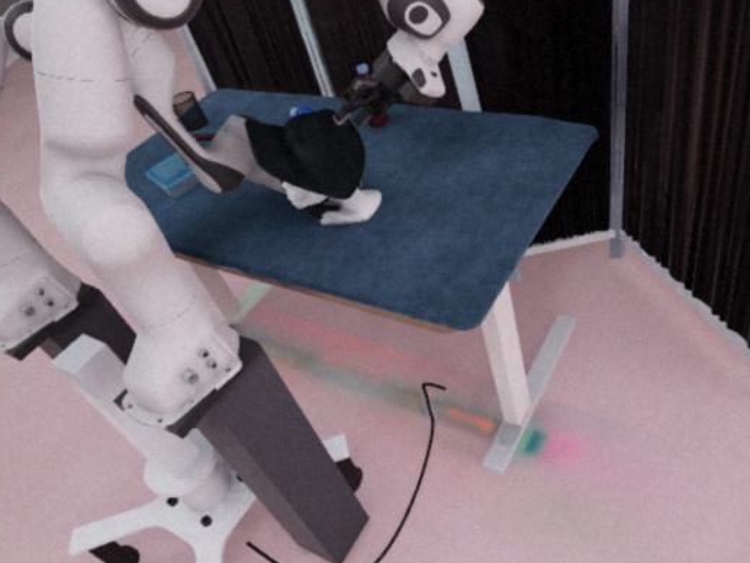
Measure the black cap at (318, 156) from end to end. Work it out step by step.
True size ≈ 21.2 cm
Edge pixels: (258, 164), (365, 150)
Apparent size = √((365 - 258)² + (164 - 150)²) = 108 px
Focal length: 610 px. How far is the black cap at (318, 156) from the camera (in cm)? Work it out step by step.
Depth = focal length × true size / apparent size = 610 × 21.2 / 108 = 119.7 cm
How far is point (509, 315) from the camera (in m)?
1.46
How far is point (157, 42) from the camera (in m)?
1.17
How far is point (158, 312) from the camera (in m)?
0.96
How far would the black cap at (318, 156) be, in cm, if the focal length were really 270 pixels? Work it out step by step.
Depth = focal length × true size / apparent size = 270 × 21.2 / 108 = 53.0 cm
